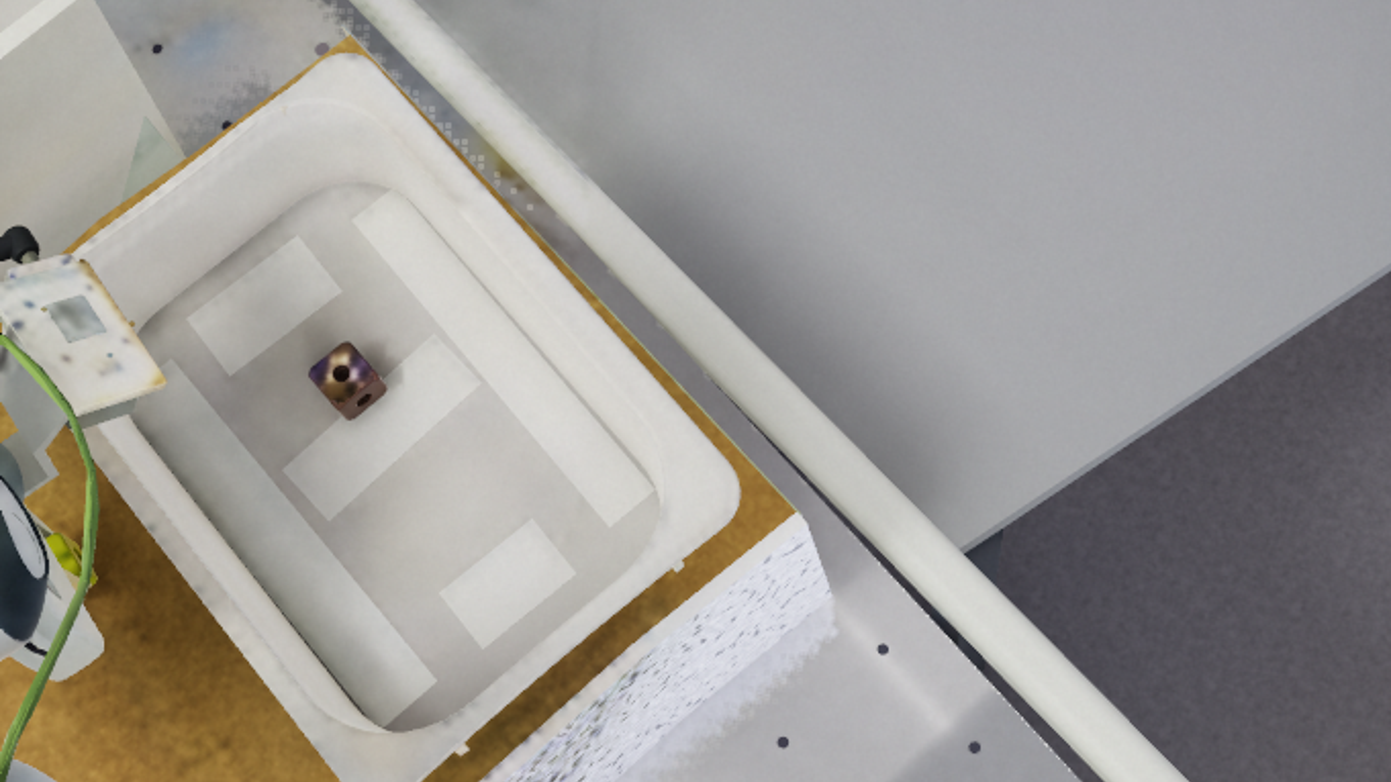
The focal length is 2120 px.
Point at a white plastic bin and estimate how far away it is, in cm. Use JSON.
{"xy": [293, 227], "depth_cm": 146.4}
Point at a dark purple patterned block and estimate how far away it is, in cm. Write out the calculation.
Pixel: (352, 399)
Endpoints: (326, 355), (369, 406)
Span in pixels = sqrt((369 - 326)^2 + (406 - 355)^2) = 67 px
Physical span: about 4.5 cm
Depth = focal length * physical span / span in pixels = 2120 * 4.5 / 67 = 142.4 cm
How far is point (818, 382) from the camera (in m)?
1.61
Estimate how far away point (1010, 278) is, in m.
1.62
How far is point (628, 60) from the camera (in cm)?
170.8
